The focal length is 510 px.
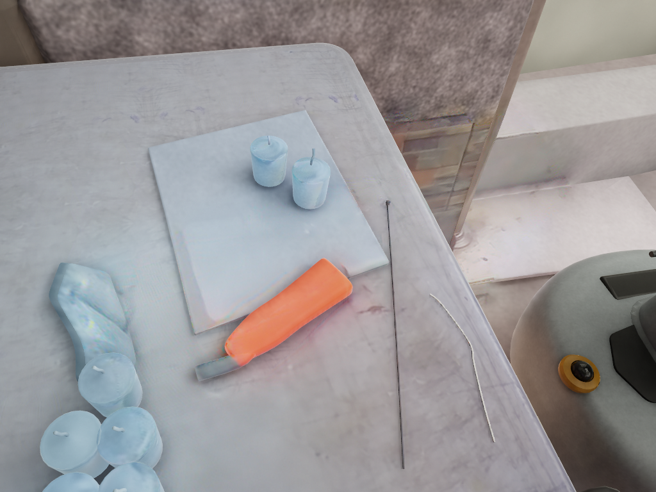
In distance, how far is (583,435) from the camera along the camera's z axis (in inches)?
35.28

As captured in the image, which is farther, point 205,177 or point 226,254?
point 205,177

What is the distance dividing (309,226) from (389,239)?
0.081 meters

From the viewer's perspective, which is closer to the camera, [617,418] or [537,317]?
[617,418]

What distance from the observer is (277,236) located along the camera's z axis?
492mm

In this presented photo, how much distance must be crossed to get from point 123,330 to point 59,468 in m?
0.121

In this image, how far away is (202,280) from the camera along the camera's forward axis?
455 millimetres

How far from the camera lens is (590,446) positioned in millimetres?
888

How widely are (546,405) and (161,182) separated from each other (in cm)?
83.6

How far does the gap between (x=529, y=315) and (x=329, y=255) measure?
743 mm

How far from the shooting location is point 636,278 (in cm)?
105.4

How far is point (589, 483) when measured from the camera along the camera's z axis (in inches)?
36.46

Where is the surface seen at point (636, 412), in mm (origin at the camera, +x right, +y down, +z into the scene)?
(535, 290, 878)

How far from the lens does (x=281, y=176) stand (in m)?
0.526

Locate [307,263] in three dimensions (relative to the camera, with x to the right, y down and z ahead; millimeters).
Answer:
(-19, 17, 476)

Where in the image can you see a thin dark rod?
(388, 202)

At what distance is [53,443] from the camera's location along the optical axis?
0.325 meters

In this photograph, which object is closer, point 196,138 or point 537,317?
point 196,138

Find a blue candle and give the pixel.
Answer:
(135, 423)
